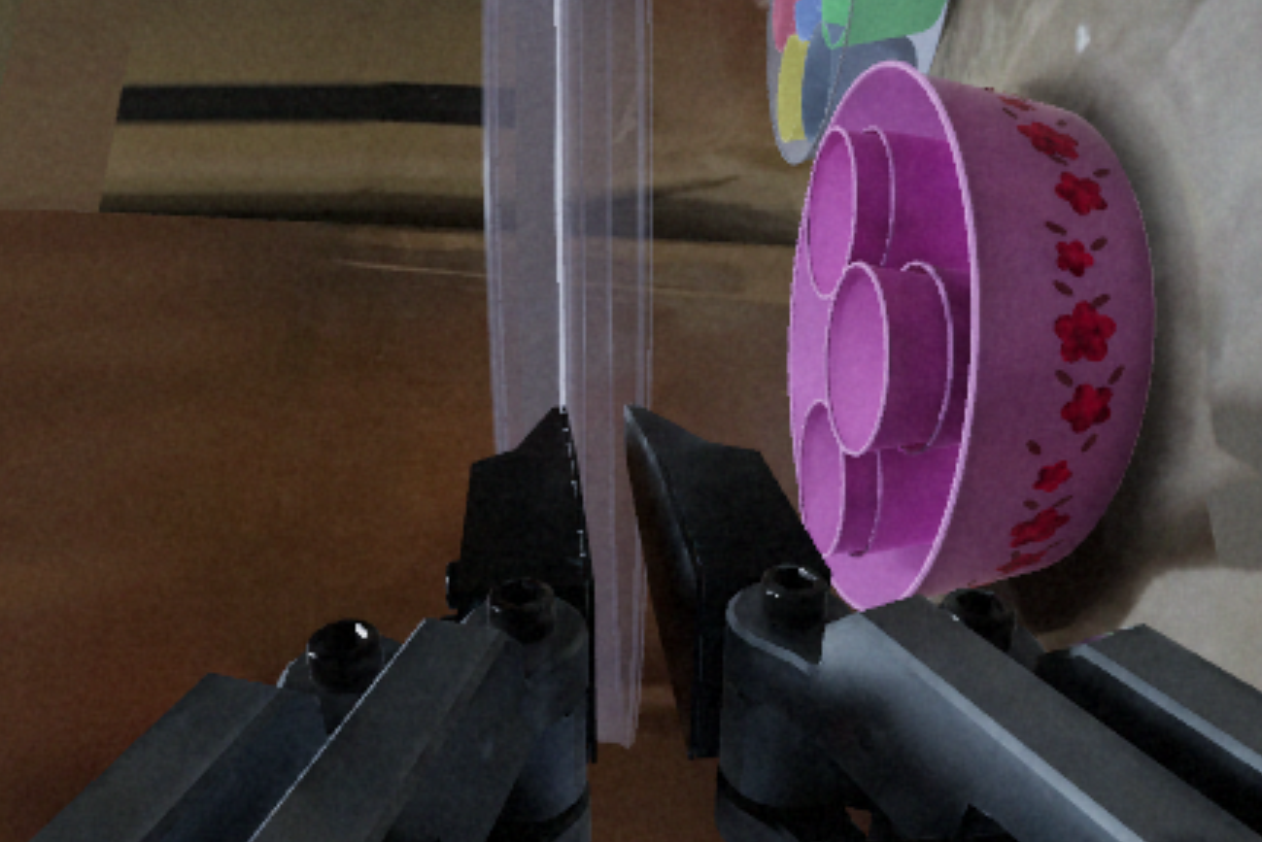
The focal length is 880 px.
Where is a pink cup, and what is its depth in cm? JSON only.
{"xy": [864, 342], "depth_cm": 39.6}
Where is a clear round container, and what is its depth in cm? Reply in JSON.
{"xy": [887, 18], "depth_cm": 48.4}
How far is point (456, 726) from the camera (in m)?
0.049
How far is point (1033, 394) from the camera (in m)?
0.307
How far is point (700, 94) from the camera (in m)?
0.724
